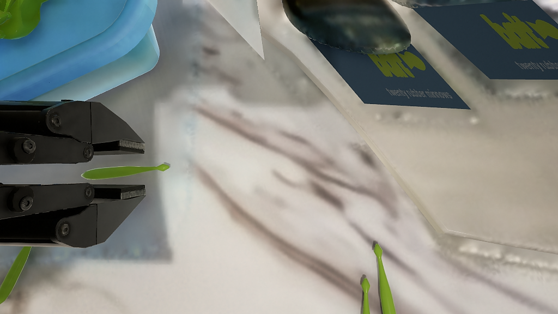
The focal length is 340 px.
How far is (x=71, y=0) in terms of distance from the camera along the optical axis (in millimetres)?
189

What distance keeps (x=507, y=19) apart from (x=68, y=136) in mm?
177

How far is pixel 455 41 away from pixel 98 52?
0.144 m

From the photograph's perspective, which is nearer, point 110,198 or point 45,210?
point 45,210

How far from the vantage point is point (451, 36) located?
0.148 metres

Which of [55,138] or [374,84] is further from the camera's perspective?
[374,84]

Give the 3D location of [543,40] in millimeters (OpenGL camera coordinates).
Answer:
(112, 49, -144)

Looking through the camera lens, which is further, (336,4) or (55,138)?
(336,4)

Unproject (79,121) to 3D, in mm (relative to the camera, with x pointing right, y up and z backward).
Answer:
(-64, 12, -110)

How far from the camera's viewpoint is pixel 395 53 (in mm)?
150

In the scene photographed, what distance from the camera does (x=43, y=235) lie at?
10.1 cm

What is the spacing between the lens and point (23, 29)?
17.7 centimetres

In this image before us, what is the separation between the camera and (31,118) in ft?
0.320

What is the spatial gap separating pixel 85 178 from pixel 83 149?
0.068m

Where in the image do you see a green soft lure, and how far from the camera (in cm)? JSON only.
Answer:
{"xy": [106, 172], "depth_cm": 16.8}

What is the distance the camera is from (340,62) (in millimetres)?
152

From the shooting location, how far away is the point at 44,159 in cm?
9.6
